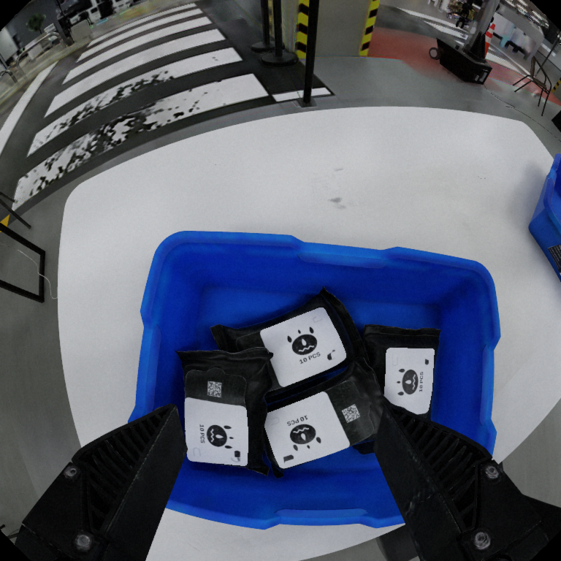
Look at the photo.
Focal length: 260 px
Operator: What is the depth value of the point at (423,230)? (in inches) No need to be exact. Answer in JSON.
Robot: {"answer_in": 12}
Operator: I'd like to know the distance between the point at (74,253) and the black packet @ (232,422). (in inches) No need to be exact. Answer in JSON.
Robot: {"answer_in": 12}
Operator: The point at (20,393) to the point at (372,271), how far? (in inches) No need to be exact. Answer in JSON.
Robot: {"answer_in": 72}
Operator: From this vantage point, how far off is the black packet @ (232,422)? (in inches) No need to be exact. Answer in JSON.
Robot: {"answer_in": 7}
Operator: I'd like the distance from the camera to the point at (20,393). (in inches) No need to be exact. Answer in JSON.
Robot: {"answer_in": 33}
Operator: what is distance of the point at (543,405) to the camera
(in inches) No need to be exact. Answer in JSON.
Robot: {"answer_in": 8}
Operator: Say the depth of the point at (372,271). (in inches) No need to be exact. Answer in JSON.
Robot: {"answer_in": 9}
